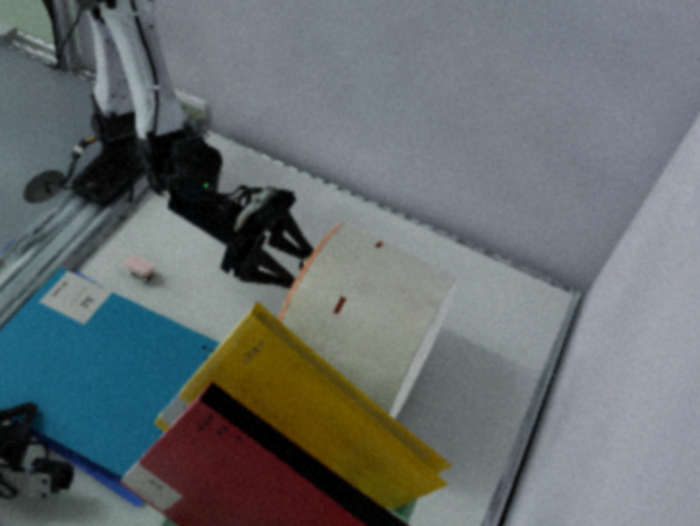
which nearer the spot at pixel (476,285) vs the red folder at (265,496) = the red folder at (265,496)
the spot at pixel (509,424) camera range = 114.9 cm
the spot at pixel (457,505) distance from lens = 106.0 cm
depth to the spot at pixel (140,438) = 101.0 cm
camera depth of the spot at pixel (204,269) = 125.0 cm
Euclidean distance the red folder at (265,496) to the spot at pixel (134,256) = 59.9 cm
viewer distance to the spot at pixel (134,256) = 121.6 cm
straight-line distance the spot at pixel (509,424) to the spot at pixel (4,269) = 79.9 cm
